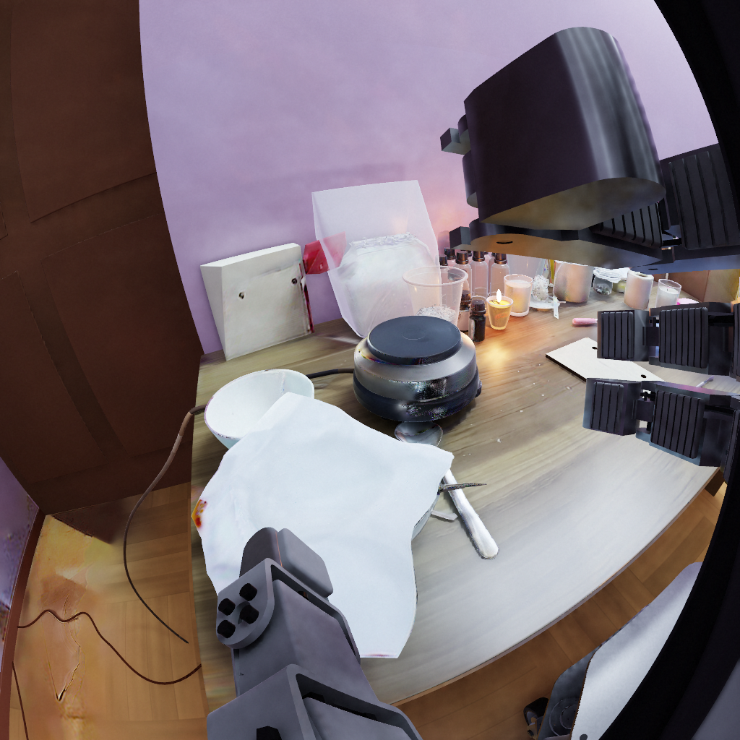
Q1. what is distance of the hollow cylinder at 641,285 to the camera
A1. The hollow cylinder at 641,285 sits about 571 mm away.

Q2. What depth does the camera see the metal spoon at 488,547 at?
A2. Roughly 254 mm from the viewpoint.

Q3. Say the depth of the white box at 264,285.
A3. The camera is 546 mm from the white box at 264,285.

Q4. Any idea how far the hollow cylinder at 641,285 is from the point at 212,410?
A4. 765 mm or so.

